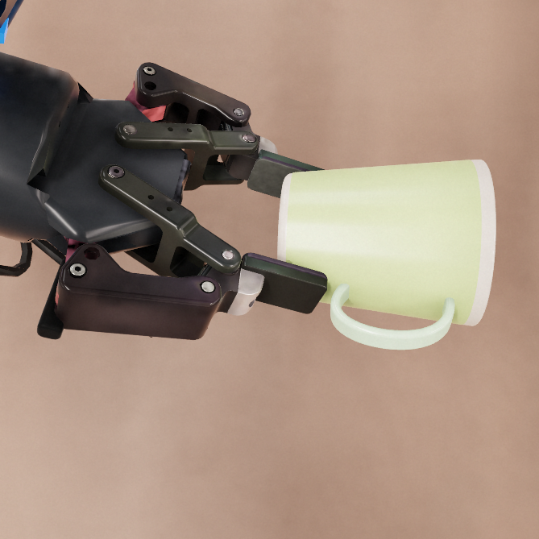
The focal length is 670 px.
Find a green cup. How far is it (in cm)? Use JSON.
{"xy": [449, 221], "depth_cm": 27.3}
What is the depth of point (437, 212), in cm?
27.5
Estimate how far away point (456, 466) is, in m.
0.539
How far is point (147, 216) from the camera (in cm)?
26.6
